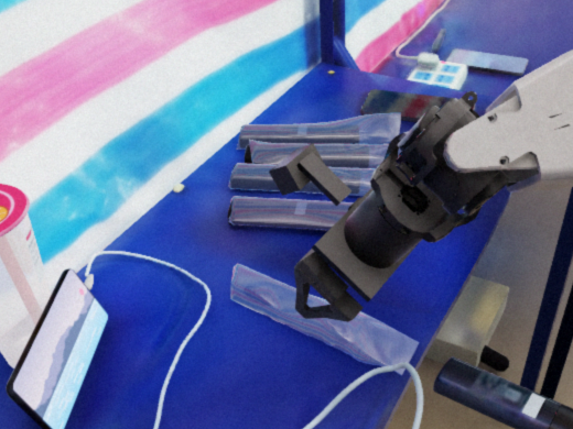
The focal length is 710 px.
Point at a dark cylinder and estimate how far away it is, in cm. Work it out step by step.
Position in the image: (483, 386)
Edges: (439, 370), (551, 422)
Apparent span = √((551 − 439)² + (422 − 370)²) = 123 px
Actual span ≈ 10.7 cm
Distance from the camera = focal length × actual span ÷ apparent span = 710 × 10.7 ÷ 123 = 61.8 cm
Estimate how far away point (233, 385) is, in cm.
68.3
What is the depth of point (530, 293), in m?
1.866
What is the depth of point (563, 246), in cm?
121.5
